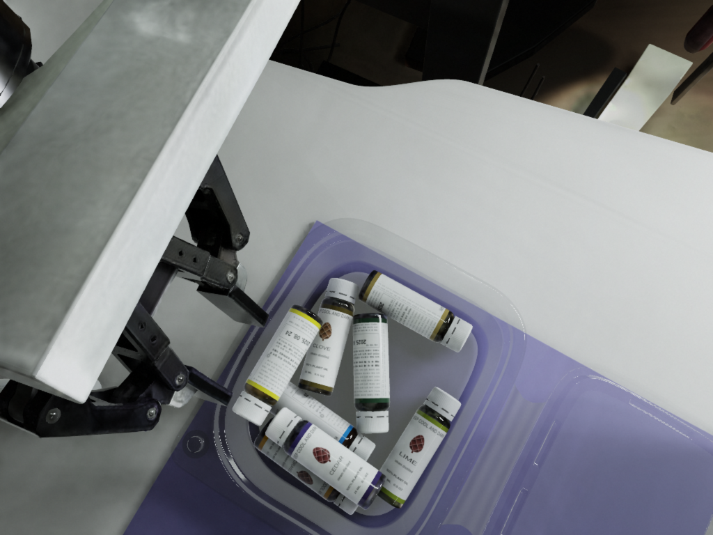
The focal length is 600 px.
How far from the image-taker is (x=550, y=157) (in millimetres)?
447

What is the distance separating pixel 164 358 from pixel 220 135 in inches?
5.31

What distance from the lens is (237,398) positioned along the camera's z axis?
0.377m

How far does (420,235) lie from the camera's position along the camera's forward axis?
0.439 meters

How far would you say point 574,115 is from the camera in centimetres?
45.3

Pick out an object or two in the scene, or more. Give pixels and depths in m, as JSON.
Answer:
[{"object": "white vial", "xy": [418, 314], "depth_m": 0.398}]

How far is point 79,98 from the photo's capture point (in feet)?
0.465

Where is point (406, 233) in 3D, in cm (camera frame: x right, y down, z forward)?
(3.7, -2.5, 44.0)

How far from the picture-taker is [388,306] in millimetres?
402

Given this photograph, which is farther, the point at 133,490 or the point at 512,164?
the point at 512,164

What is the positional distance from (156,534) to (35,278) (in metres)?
0.339

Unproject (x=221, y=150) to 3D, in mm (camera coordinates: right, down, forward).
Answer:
(-104, -91, 463)

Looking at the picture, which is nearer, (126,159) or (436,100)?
(126,159)

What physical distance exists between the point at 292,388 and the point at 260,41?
0.274m

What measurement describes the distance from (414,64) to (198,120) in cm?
119.2

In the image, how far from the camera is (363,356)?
395mm

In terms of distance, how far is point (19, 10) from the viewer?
501mm
